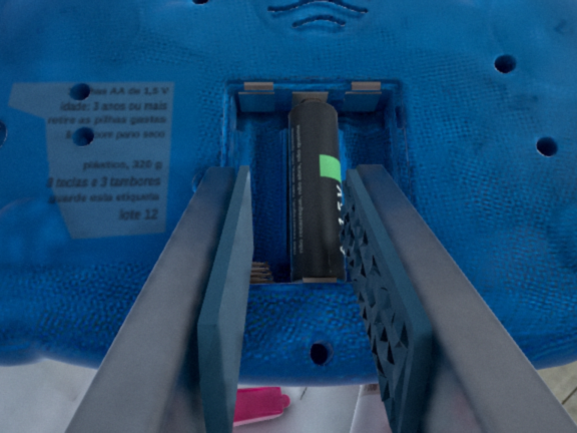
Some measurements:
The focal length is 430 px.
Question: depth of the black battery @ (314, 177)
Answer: Somewhere near 11.2 centimeters.

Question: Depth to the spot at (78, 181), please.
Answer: About 10.9 centimeters.

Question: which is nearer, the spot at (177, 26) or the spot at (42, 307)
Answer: The nearer one is the spot at (42, 307).

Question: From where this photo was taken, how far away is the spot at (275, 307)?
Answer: I'd estimate 10.1 centimeters.

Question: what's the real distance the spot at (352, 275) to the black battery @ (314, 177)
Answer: approx 3.6 centimeters

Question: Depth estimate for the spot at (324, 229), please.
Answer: 10.8 centimeters, roughly.

